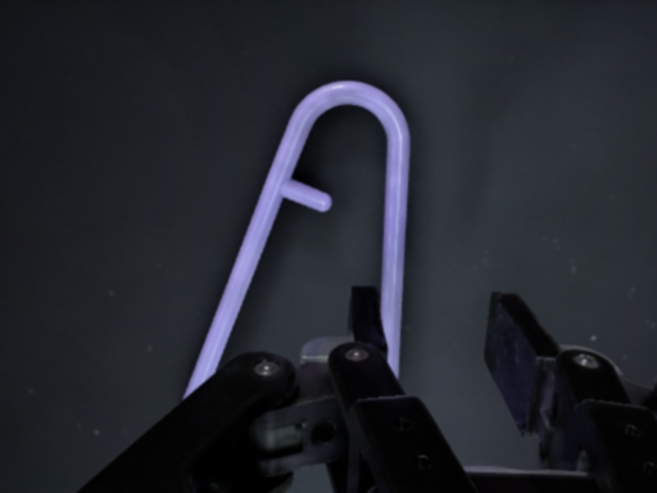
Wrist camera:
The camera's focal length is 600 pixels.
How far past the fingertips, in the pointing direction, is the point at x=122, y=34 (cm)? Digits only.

3.1

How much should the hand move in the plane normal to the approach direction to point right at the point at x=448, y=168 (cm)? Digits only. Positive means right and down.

(1.0, -3.7)

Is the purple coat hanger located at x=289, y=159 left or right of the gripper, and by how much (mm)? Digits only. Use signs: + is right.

-40

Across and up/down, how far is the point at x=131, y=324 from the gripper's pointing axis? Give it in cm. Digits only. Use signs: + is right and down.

(-9.5, 1.6)

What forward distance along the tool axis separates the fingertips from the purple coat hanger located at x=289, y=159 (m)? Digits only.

0.026

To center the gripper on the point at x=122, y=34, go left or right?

left

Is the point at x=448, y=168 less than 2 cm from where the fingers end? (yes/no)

no

